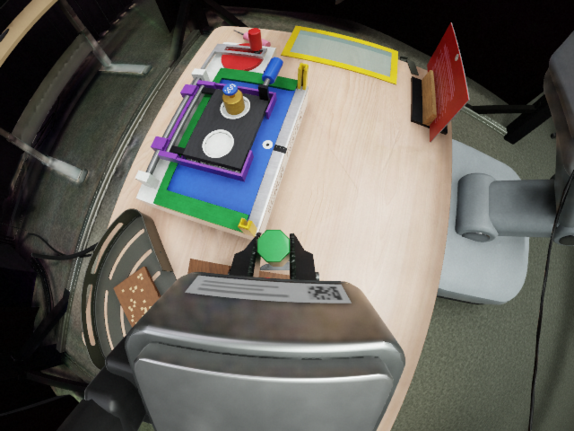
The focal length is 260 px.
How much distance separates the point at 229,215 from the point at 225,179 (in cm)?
5.6

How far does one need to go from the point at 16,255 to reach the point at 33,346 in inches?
25.39

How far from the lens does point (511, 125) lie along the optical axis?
101.3cm

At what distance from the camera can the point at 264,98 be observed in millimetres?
362

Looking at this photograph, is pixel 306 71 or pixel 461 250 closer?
pixel 306 71

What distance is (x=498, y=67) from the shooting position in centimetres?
88.0

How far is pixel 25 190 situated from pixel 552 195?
2.519m

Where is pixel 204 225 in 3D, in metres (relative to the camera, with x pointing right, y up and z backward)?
(-0.133, -0.017, -0.400)

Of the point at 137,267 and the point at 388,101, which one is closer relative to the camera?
the point at 137,267

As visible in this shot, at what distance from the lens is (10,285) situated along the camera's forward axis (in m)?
0.708

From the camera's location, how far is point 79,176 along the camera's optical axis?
3.376 ft

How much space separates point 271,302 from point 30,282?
1628 mm

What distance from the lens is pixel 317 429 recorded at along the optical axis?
0.088ft

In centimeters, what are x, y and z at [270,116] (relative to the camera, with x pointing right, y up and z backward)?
(-2.6, 15.4, -37.9)

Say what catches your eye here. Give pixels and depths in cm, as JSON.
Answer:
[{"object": "yellow bordered panel", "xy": [385, 57], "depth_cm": 48.5}, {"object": "tester", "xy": [256, 65], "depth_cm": 42.2}, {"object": "slotted corner shelf tray", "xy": [145, 241], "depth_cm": 39.3}, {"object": "blue panel", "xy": [209, 192], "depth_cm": 35.1}, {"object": "wooden holder", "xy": [423, 105], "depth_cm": 44.1}, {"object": "red panel", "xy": [448, 57], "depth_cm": 35.9}]

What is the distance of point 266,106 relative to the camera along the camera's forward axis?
14.36 inches

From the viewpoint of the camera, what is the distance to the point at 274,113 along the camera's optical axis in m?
0.381

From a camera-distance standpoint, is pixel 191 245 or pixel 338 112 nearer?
pixel 191 245
